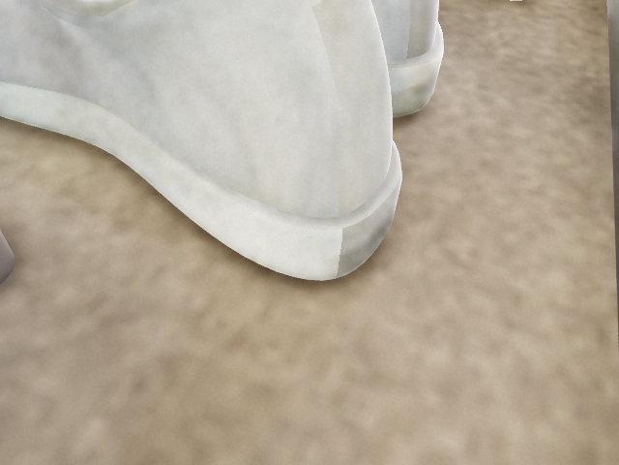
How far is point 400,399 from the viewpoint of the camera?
0.532ft

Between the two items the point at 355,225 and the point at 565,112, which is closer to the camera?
the point at 355,225

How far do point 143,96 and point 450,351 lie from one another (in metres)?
0.122

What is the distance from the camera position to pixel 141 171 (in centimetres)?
20.9

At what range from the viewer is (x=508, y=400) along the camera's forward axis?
164mm

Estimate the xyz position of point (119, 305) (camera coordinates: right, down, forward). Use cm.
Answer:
(-5.9, 2.3, 17.9)

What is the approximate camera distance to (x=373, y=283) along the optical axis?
18.9cm

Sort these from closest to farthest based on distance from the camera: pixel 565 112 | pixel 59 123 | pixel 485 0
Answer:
pixel 59 123 → pixel 565 112 → pixel 485 0

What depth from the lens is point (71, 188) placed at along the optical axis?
0.693 feet

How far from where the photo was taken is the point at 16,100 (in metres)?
0.220

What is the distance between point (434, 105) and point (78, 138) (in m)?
0.153

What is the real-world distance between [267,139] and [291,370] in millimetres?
67

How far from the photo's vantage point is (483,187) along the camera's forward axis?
223mm

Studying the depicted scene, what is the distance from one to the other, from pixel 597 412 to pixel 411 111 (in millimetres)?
141

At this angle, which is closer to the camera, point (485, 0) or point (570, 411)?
point (570, 411)

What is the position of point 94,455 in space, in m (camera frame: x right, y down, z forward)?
(-0.056, 0.058, 0.148)

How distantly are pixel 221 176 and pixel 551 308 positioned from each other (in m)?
0.116

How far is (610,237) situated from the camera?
20.9 cm

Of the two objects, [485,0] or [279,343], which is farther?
[485,0]

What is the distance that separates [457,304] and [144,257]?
10.5 centimetres

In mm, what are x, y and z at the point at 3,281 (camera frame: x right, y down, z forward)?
(-96, 15, 181)

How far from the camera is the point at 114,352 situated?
0.168 metres

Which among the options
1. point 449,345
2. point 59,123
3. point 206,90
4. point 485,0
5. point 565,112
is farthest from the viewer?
point 485,0
